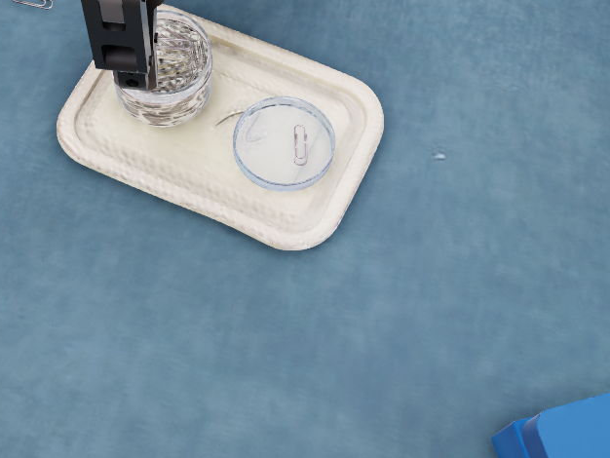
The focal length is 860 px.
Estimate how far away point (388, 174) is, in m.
0.518
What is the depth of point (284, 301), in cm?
48.7
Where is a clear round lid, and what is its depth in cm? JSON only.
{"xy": [256, 130], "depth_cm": 51.9}
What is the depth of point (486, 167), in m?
0.521
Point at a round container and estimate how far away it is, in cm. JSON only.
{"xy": [169, 106], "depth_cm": 49.7}
